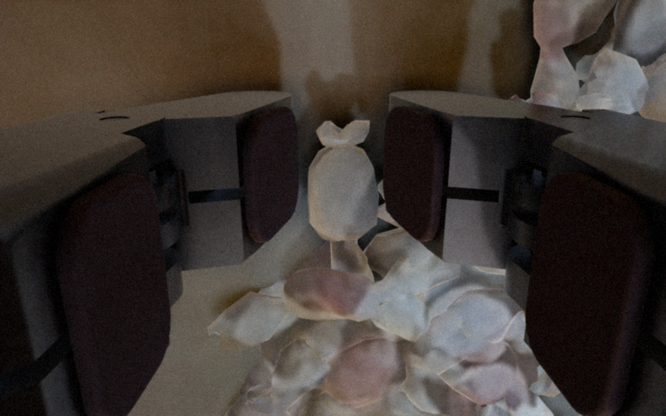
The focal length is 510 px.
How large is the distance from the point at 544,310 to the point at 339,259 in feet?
0.293

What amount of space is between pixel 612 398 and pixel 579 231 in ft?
0.066

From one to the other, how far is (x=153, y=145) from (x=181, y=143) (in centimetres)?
1.3

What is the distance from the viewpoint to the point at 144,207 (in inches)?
2.74

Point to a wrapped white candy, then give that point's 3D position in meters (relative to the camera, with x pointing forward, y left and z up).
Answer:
(356, 213), at (0.150, -0.007, -0.002)

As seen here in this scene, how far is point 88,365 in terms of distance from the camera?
2.29 inches

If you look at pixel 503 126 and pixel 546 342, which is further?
pixel 503 126

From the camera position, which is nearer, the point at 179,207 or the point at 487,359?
the point at 179,207

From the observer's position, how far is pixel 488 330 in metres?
0.162

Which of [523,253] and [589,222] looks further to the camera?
[523,253]

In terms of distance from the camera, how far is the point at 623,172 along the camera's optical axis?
61mm

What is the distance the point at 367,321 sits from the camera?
0.549 feet

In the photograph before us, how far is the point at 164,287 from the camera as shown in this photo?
0.078 m

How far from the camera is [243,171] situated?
0.110 meters

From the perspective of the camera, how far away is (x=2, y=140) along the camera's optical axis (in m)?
0.074

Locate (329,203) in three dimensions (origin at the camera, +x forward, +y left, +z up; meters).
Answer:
(0.147, 0.001, 0.001)

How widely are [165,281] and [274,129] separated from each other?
0.171ft

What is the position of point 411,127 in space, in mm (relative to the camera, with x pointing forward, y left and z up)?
(119, -18, 19)
